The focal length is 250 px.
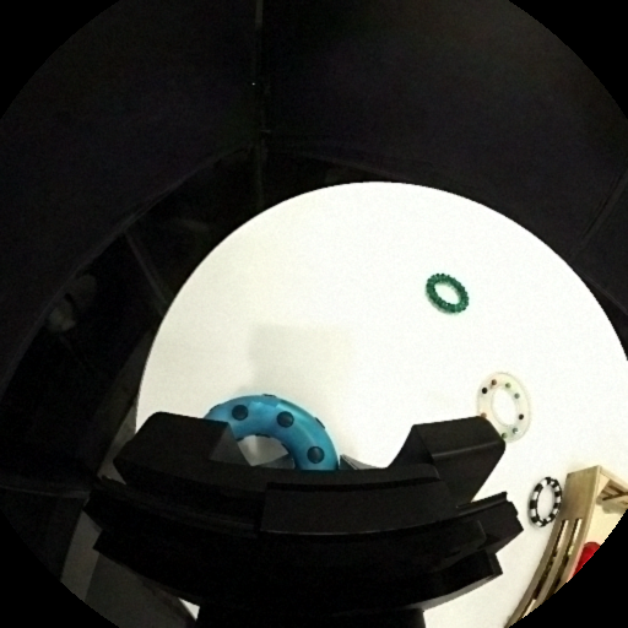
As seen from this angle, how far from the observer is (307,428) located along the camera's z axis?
13.6cm

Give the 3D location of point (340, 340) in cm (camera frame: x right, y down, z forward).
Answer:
(2.7, 2.7, 26.0)

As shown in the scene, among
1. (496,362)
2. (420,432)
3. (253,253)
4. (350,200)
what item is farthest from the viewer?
(350,200)

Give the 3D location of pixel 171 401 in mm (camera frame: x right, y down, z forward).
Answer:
(-137, 84, 208)

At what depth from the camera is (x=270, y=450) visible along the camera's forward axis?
19.2 cm

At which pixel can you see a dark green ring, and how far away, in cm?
(431, 292), 29.6 cm

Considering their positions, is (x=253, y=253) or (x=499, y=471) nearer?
(x=499, y=471)

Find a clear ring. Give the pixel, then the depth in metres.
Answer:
(520, 400), 0.203 metres

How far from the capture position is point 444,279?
0.31m

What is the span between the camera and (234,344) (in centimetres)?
25.0

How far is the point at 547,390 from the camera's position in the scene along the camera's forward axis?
22.5 cm

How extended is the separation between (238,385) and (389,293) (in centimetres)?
20.3

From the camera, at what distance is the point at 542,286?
1.134 ft

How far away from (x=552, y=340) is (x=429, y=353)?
0.25m

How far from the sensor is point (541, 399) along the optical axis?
0.22 meters

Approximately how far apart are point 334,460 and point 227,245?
30.9 centimetres

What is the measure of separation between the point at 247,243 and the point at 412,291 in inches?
9.26

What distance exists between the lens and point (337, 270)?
0.32m

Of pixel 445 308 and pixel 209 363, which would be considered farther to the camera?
pixel 445 308
